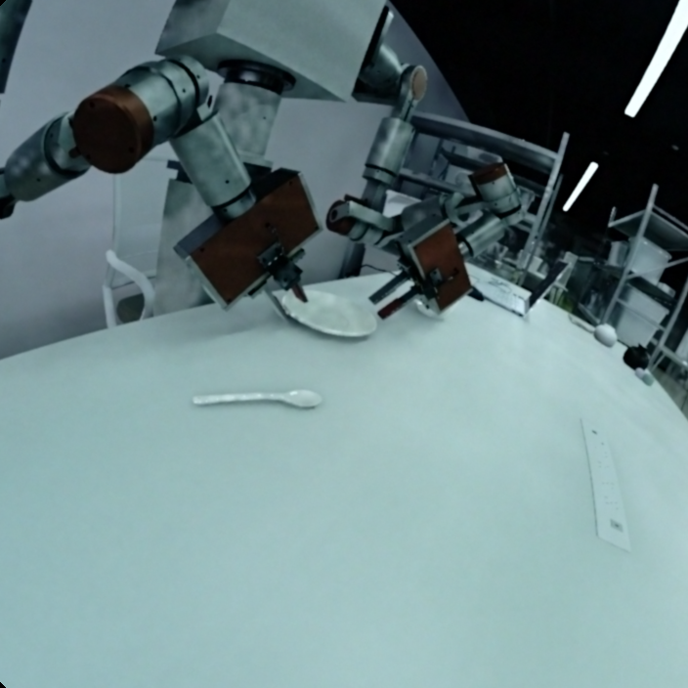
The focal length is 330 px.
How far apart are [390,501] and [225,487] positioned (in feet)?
0.417

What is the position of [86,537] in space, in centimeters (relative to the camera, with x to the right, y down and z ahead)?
(-15.6, 11.7, 13.6)

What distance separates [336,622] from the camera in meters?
0.147

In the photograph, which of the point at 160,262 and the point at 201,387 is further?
the point at 160,262

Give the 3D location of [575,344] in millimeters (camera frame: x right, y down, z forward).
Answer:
(821, 2, 994)

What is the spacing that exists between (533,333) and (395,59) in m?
0.825

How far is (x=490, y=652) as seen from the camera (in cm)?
13.5

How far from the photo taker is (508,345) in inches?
27.72

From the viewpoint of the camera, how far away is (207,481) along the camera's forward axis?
21.1 cm

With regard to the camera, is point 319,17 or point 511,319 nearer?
point 319,17

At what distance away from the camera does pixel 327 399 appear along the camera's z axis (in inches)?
13.52

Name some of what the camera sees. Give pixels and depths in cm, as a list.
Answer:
- laptop [518,309]: 106.0 cm
- white saucer [358,322]: 52.4 cm
- white spoon [304,397]: 32.8 cm

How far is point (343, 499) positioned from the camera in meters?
0.234

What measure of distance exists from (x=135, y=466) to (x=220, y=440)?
0.074m

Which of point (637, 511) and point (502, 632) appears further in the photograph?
point (637, 511)

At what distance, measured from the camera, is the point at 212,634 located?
0.392ft

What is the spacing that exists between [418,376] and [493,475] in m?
0.178

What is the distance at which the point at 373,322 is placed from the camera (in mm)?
516
